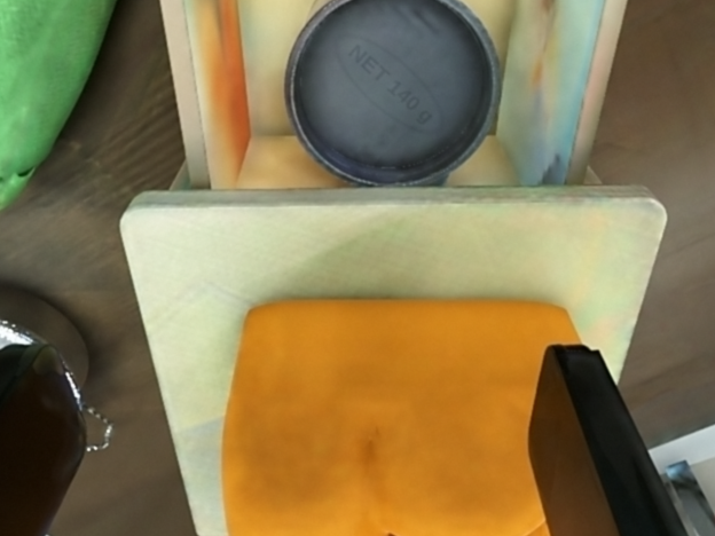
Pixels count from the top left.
how far is the silver metal pot seen at <29, 313> in front of gripper along the direction its pointing
(in millimeters) Tell me briefly.
Estimated 160 mm.

Say whether the arm needs to shift left or right to align with the silver metal pot seen at <29, 313>. Tell me briefly.
My answer: left.

To center the gripper on pixel <708, 282>, go left or right? Tell me briefly.
I'm going with right.

Is pixel <708, 282> beyond where the jaws end up after a 80 mm advance along their pointing direction? Write 1 for yes and 0 for no.
1

